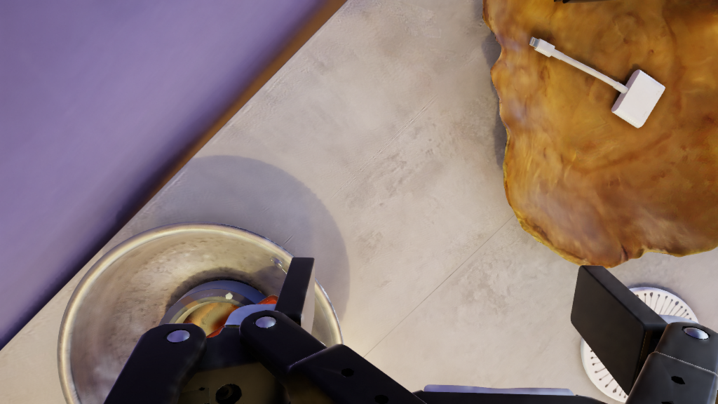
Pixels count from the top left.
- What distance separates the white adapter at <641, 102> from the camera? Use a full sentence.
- From the viewpoint of this photo, the white adapter at <641, 102> is 0.376 m away.
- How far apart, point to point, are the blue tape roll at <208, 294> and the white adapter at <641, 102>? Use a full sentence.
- Going straight from the blue tape roll at <208, 294> to the white adapter at <641, 102> covers 0.373 m.
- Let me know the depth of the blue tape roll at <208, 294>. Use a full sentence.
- The distance from the camera to the blue tape roll at <208, 294> is 0.379 m.
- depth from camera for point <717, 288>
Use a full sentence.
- In camera coordinates, point <717, 288> has a depth of 0.417 m.
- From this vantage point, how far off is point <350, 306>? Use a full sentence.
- Point <350, 306> sits 0.412 m from the camera.
